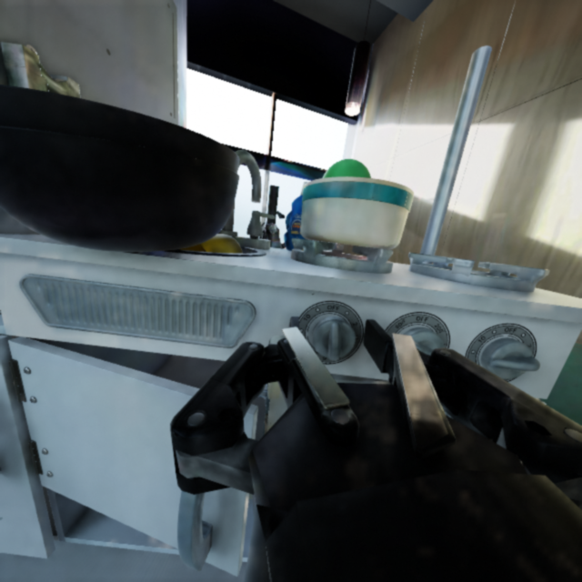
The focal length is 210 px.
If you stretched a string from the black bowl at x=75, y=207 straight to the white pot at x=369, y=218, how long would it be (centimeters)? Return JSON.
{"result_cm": 21.1}
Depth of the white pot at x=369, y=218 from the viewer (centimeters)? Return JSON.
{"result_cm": 19.9}
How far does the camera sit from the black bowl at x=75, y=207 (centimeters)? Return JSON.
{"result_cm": 11.4}
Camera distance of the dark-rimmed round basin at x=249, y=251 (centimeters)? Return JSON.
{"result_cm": 32.1}
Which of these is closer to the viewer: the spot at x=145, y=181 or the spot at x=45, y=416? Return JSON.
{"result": "spot at x=145, y=181"}
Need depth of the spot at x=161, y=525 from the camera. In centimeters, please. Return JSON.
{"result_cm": 19.9}
